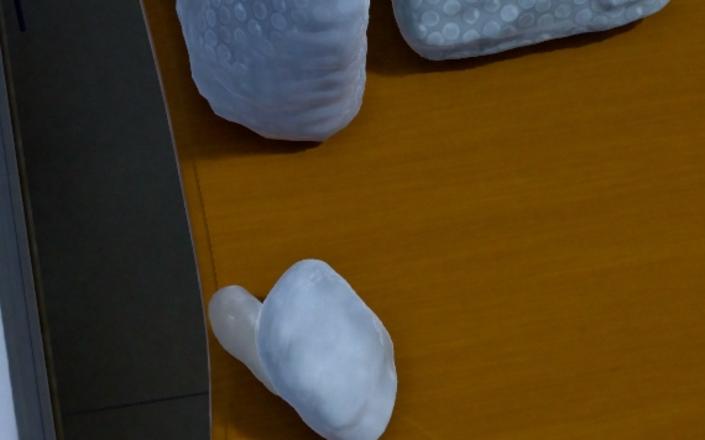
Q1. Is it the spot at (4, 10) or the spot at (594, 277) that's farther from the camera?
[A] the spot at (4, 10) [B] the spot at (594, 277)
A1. A

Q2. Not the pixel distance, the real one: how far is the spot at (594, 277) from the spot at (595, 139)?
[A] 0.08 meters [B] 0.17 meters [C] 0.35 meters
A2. A

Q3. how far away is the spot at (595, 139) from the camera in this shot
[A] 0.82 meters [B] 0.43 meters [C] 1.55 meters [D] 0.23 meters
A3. C

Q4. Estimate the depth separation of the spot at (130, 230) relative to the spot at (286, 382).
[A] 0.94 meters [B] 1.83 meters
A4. A

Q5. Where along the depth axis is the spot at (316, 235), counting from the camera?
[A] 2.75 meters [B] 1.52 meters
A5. B

